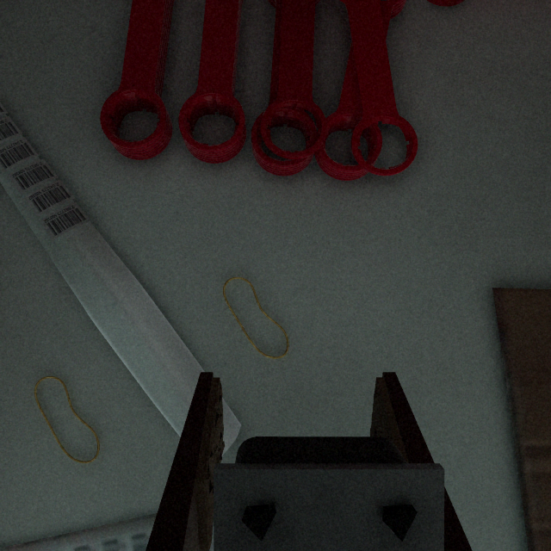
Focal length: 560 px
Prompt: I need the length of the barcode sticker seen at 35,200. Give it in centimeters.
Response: 2.5

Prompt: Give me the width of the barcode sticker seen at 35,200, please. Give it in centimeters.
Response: 1.5

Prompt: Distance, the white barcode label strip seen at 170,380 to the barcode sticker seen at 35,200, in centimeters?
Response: 13.8

